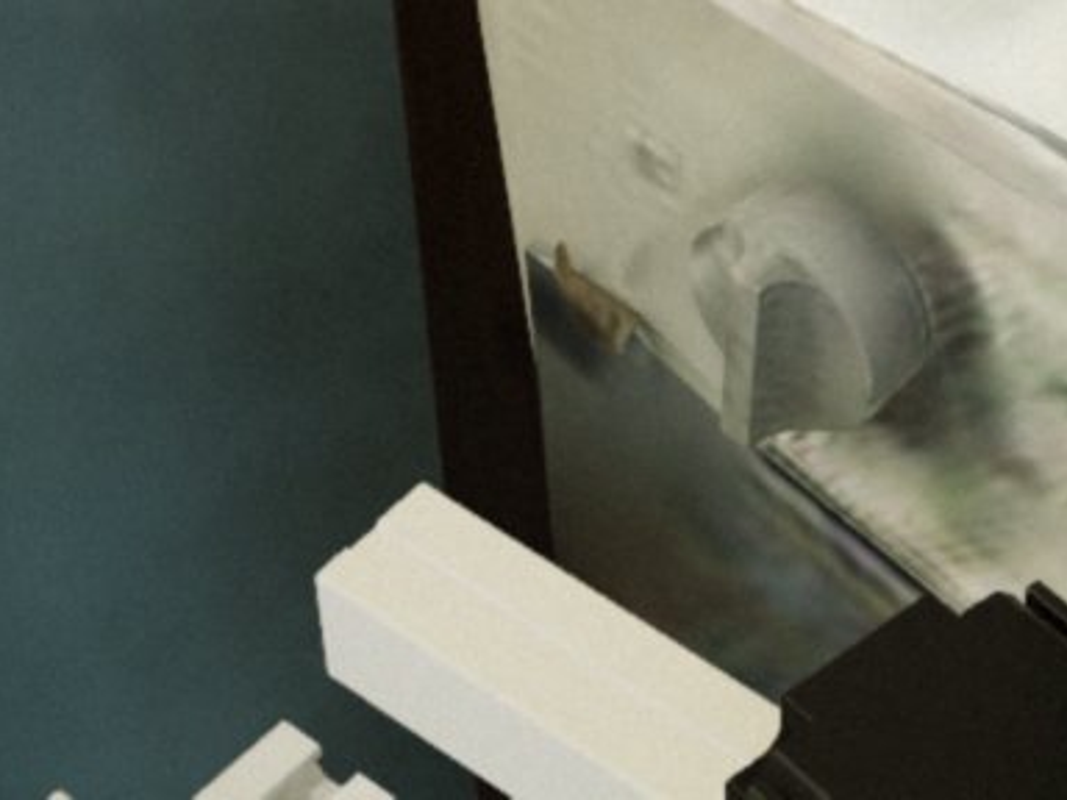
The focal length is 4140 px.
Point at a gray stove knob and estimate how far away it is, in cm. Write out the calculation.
Position in the image: (826, 337)
Endpoints: (783, 178), (837, 430)
Span in the image = √((837 − 783)² + (430 − 178)²) = 258 px
True span ≈ 4.0 cm
Depth = focal length × true span / span in the image = 4140 × 4.0 / 258 = 64.2 cm
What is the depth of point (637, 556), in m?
0.734
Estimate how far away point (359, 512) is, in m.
1.029
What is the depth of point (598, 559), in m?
0.746
